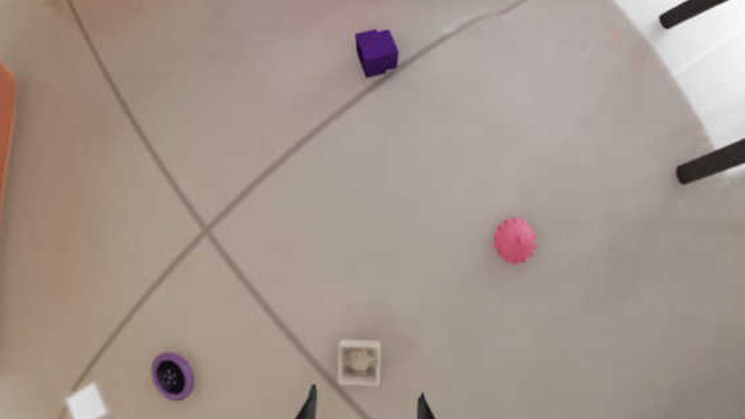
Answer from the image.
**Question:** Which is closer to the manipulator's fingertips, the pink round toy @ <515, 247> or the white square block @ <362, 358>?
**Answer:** The white square block.

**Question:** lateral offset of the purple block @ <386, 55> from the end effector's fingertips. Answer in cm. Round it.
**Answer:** Right: 1 centimetre.

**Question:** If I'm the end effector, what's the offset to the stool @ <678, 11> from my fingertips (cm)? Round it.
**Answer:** Right: 27 centimetres / up: 23 centimetres / forward: 15 centimetres.

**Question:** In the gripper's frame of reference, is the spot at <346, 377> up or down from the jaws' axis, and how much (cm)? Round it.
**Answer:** You'd move 3 centimetres down.

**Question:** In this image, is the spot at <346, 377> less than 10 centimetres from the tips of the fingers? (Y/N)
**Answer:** Y.

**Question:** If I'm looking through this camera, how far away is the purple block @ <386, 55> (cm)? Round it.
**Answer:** 18 centimetres.

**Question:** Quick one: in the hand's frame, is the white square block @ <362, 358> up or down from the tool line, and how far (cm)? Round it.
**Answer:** Shift 2 centimetres down.

